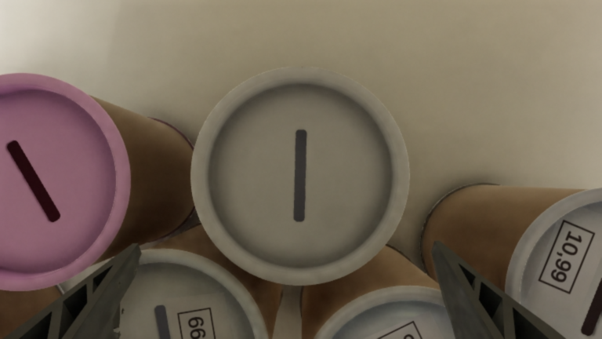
The arm's lateral step to align the jaws with point (202, 230) is 1.7 in left.
Point (444, 146) lies to the gripper's right.
From the end effector fingertips to point (320, 106) it is 2.1 in.
The picture puts point (202, 230) at a depth of 7.9 in.
Projected onto the approach axis, the distance from the fingertips to point (444, 146) comes to 4.7 in.
